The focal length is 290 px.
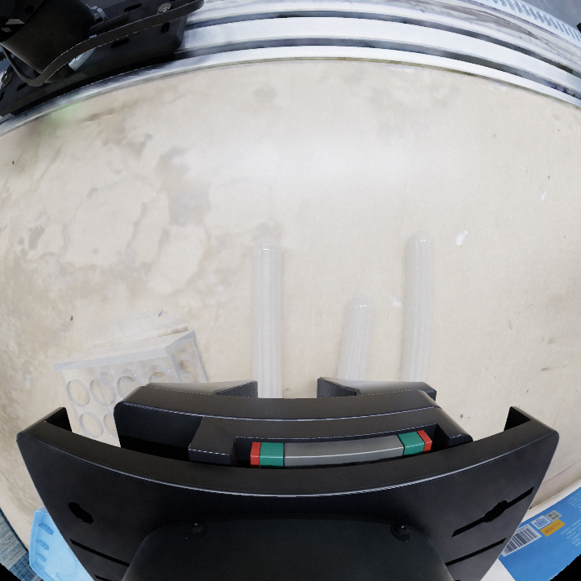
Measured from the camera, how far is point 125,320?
149 mm

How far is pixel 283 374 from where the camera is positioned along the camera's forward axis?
148 millimetres

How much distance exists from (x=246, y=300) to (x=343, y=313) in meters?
0.05

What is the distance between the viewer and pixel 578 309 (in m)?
0.14

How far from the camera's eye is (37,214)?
0.15 meters

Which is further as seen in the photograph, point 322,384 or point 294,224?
point 294,224

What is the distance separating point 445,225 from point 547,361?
0.13m

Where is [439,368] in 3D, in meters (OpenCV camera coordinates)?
(0.082, 0.046, 0.146)

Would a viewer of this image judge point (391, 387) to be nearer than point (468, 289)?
Yes

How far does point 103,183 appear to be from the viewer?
0.14 meters

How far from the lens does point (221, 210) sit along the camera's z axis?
142 mm

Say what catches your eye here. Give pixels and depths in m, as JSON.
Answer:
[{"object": "test tube", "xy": [269, 290], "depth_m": 0.131}]

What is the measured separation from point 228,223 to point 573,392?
11.10 inches

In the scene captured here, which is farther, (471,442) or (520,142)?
(520,142)

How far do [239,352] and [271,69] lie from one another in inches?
6.32

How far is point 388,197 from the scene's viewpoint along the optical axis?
0.457 ft

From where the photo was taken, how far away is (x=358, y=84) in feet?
0.44

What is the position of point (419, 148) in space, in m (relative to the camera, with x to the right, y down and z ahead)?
(0.072, -0.075, 0.136)
